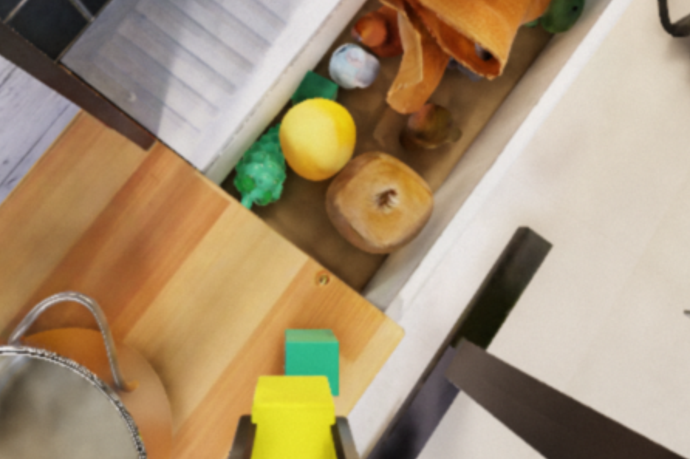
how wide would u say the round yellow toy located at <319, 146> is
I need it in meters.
That'd be about 0.059 m.

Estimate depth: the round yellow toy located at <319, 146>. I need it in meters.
0.290 m, roughly.

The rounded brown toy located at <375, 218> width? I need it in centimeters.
Roughly 7.3 cm.

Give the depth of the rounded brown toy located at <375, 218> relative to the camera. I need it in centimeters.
Depth: 28.0 cm.

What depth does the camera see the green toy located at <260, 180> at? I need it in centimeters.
About 30.6 cm.

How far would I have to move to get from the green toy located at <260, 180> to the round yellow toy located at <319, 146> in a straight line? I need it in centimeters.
The distance is about 5.3 cm.

